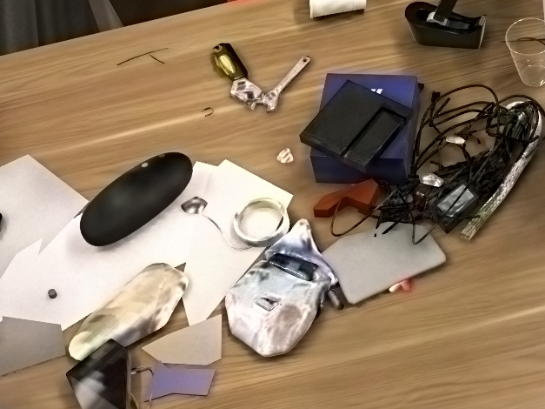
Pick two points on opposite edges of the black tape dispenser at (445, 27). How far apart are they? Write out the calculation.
True size ≈ 15.1 cm
Edges: (406, 20), (483, 35)
Size in the image = √((483 − 406)² + (35 − 20)²) = 78 px
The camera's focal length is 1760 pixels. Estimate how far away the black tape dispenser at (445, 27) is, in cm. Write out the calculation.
Depth = focal length × true size / size in the image = 1760 × 15.1 / 78 = 340.7 cm
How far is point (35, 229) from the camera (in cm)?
322.0
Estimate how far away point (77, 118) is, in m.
3.397
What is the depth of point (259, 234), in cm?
316.1
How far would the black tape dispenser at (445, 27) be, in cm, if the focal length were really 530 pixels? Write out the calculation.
Depth = focal length × true size / size in the image = 530 × 15.1 / 78 = 102.6 cm
